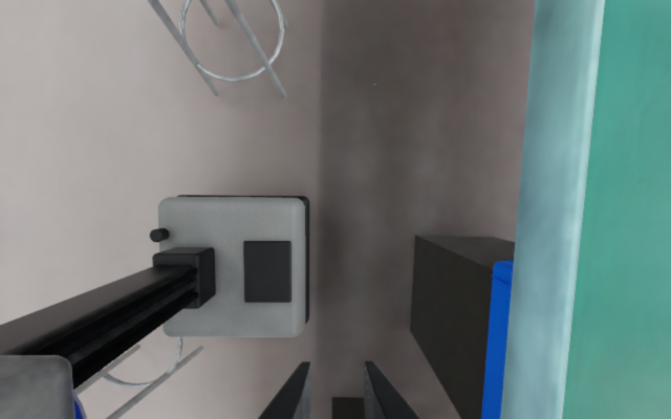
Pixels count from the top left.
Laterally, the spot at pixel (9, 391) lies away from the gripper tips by 268 millimetres to the left.
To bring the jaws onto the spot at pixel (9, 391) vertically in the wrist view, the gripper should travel 102 millimetres down.
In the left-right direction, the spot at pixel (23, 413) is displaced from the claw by 261 millimetres to the left.
